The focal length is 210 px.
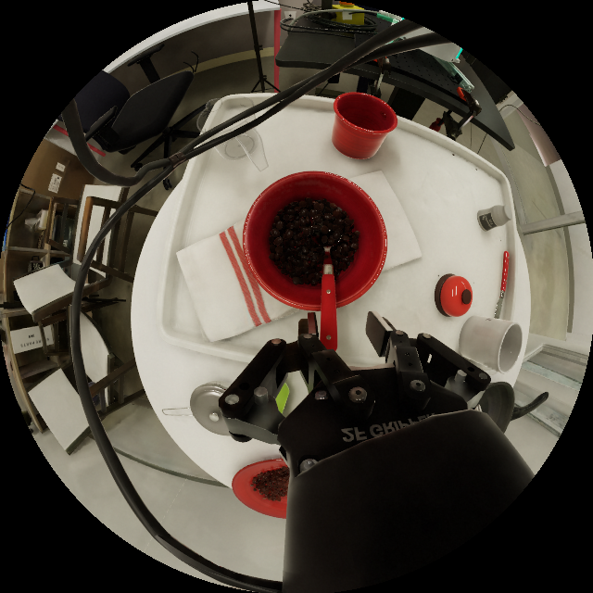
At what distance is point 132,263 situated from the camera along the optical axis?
3.336 ft

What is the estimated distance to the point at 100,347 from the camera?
2.065ft

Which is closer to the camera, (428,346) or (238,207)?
(428,346)

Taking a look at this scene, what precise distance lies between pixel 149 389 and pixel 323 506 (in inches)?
16.40

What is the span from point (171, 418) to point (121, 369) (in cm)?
66.3

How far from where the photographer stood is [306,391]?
0.290 metres

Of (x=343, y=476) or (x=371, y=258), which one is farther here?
(x=371, y=258)

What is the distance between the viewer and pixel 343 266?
0.829 feet

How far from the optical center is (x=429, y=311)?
27.6 centimetres

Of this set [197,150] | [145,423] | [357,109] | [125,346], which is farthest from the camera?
[125,346]

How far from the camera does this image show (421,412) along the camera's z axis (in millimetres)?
62

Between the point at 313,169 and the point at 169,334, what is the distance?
329 mm

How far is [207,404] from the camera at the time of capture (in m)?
0.258

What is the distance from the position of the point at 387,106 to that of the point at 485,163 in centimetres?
27.3

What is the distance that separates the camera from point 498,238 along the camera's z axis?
265 mm

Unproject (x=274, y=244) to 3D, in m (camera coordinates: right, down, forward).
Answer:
(-0.027, -0.066, 0.252)

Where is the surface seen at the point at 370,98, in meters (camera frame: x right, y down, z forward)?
(0.108, -0.289, 0.187)
